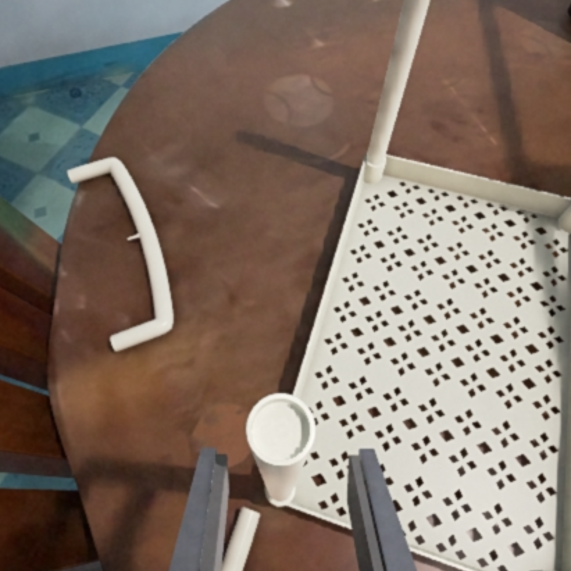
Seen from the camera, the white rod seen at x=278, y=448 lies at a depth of 0.112 meters.
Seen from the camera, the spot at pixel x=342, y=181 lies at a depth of 0.460 meters.
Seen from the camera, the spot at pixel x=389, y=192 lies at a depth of 0.455 meters.
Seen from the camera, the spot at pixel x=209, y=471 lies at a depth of 0.125 meters.
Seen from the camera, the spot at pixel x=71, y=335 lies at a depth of 0.392 meters.
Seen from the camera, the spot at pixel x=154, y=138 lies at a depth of 0.481 meters.
